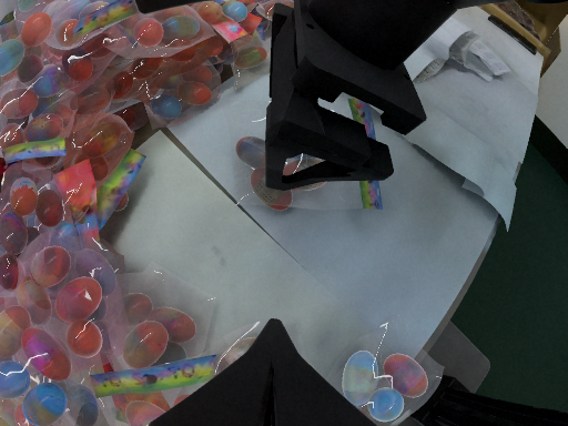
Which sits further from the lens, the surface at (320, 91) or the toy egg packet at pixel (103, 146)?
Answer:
the toy egg packet at pixel (103, 146)
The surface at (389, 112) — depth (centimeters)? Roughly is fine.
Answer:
11cm
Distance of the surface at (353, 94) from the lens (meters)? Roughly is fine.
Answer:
0.10m
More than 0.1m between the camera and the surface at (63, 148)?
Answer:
yes
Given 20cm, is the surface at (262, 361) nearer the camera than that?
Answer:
yes
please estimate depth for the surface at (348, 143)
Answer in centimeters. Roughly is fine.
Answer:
11cm
